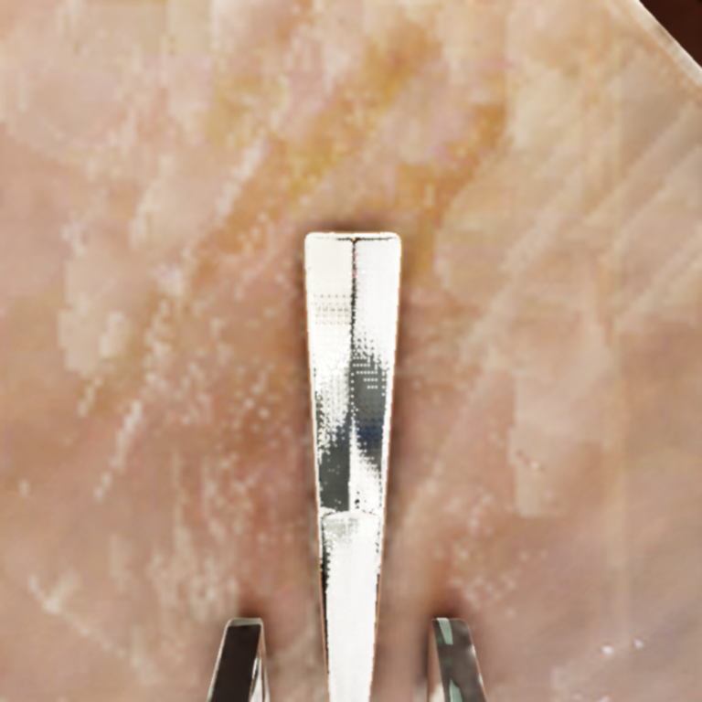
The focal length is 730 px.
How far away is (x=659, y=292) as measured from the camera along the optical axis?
0.378 ft

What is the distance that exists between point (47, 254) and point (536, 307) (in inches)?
3.06

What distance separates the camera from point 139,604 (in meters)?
0.136

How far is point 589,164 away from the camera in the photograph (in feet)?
0.356

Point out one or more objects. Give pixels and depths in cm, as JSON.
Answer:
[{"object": "spoon", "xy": [340, 401], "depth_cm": 11.8}]

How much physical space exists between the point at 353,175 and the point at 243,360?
0.114 ft

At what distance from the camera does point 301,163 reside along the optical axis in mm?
109

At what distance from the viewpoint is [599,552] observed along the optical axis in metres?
0.131

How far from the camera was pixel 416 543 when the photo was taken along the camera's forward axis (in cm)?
13.1

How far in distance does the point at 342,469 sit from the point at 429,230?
1.64 inches

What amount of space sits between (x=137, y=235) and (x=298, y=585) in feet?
0.227

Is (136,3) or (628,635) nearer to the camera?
(136,3)

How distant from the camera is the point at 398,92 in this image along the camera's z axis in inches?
4.14

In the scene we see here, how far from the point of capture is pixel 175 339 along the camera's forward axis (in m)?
0.118

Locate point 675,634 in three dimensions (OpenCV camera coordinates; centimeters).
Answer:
(6.2, 5.4, 13.8)

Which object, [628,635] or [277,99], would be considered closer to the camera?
[277,99]

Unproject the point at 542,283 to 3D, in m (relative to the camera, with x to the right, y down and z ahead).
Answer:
(0.030, -0.011, 0.115)
